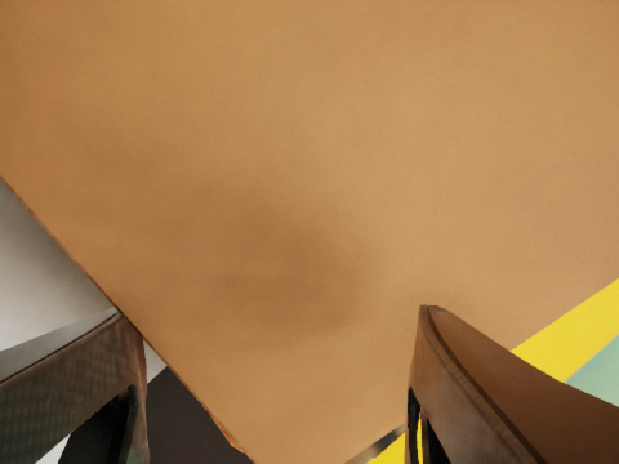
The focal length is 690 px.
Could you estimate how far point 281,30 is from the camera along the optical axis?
8.2 cm

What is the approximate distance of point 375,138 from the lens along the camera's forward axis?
0.305 feet

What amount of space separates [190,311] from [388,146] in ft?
0.12

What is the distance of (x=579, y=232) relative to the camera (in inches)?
4.47

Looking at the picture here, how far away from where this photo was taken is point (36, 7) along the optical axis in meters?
0.07

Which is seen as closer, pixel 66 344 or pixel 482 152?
pixel 66 344

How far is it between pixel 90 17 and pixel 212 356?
0.05 m

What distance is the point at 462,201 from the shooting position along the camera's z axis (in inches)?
4.04

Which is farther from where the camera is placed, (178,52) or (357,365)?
(357,365)

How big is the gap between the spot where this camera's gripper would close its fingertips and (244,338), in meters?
0.005

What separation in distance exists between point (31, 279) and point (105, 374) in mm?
61

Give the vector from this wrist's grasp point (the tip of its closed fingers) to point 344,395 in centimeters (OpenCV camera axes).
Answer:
(1.1, 1.0, 1.3)

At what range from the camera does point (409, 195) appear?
0.10 meters

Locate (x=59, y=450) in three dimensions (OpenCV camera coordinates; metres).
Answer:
(-0.055, 0.048, 0.155)

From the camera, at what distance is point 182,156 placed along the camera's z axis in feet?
0.28

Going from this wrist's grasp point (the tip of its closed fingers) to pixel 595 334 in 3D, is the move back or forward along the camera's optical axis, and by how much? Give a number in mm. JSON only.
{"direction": "forward", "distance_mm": 505}

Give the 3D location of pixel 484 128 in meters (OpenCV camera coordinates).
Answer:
(0.025, -0.015, 0.098)

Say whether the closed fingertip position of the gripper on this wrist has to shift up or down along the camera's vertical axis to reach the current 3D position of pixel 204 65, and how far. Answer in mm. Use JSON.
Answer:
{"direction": "up", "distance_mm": 36}

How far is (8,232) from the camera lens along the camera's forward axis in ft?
0.43

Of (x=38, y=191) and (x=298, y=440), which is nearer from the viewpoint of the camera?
(x=38, y=191)

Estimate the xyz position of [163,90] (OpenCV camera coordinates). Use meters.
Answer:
(-0.017, -0.016, 0.081)

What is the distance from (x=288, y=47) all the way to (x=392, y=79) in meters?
0.01

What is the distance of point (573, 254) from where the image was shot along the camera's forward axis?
11.5 cm

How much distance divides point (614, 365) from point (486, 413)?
64.8 cm
